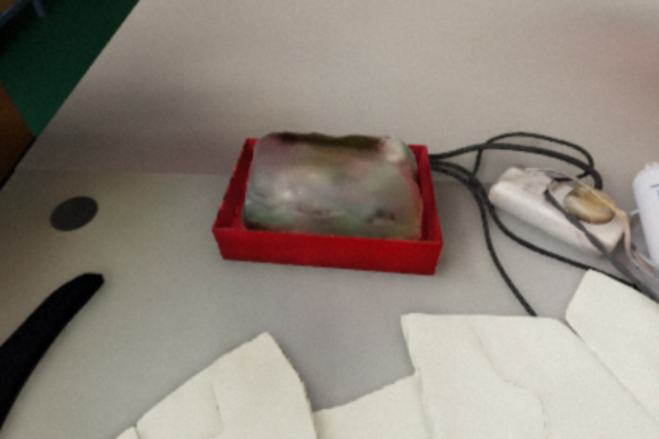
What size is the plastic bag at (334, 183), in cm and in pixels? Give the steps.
Physical size ≈ 16.6 cm
Opposite edges: (248, 178), (419, 189)
Apparent size = √((419 - 248)² + (189 - 178)²) = 171 px
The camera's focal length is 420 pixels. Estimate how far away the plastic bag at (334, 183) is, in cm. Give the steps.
Distance = focal length · physical size / apparent size = 420 · 16.6 / 171 = 40.8 cm
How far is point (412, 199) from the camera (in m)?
0.399
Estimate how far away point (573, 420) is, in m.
0.312
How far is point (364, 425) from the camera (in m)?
0.321
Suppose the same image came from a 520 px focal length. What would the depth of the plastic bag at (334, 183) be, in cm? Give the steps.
Distance = focal length · physical size / apparent size = 520 · 16.6 / 171 = 50.5 cm
